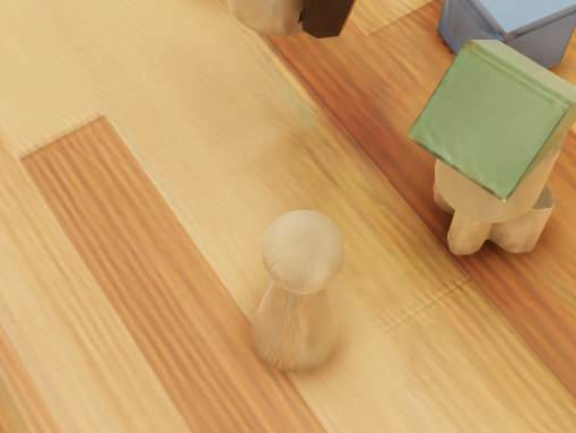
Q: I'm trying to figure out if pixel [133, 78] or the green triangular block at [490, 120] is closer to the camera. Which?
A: The green triangular block at [490, 120] is closer to the camera.
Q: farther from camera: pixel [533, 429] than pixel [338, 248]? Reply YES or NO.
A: YES
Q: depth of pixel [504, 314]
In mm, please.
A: Roughly 309 mm.
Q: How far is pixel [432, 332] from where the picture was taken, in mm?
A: Estimated at 306 mm.
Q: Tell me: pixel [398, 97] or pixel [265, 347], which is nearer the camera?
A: Pixel [265, 347], it seems.
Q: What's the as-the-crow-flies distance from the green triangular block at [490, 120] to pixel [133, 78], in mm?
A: Somewhere around 132 mm.
